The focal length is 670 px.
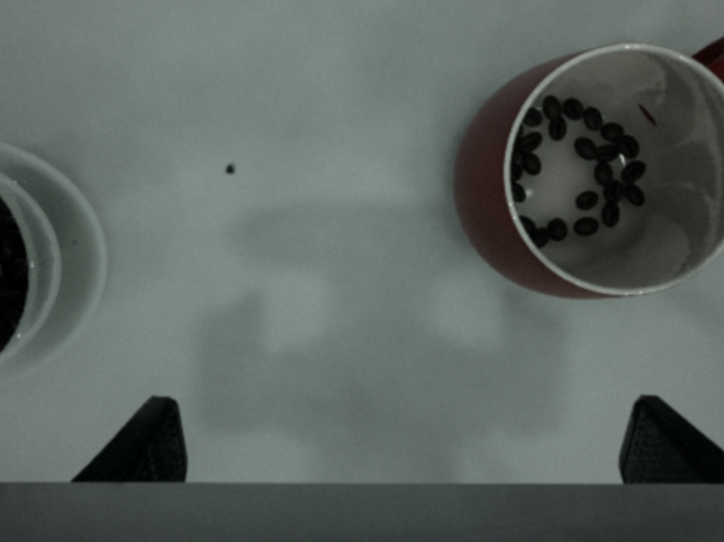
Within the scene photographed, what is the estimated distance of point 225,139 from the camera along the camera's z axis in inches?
11.55

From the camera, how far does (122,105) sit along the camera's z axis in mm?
292

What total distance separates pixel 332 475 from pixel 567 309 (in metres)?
0.131

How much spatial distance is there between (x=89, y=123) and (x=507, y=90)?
0.594 feet

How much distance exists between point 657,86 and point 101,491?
25.4 cm

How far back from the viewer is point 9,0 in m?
0.288

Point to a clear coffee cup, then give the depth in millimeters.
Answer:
(78,264), 246 millimeters

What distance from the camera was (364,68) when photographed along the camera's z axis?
0.291 metres

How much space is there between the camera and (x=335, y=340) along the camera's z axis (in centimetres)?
30.1

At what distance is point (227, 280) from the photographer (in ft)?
0.980

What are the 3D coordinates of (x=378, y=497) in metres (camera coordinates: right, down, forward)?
(0.001, 0.010, 0.030)

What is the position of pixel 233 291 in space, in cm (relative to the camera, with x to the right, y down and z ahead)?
(-5.8, 0.9, 29.9)

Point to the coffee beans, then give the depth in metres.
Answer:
[603,174], 0.280 metres

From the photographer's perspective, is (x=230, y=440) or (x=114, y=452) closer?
(x=114, y=452)

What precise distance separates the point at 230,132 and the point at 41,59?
8.8cm

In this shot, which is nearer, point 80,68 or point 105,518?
point 105,518

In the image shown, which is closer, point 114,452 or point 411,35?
point 114,452

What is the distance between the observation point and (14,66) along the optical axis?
0.291 m

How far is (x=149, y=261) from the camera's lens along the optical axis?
0.977ft
